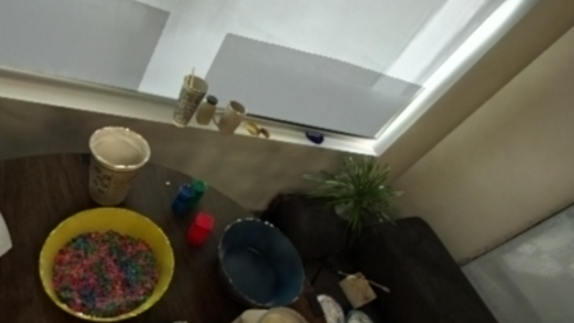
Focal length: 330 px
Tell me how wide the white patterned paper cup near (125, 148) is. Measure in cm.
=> 7.9
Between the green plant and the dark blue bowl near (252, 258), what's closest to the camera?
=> dark blue bowl
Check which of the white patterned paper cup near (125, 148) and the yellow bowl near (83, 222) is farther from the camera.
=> white patterned paper cup
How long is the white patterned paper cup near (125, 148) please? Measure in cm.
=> 13.5
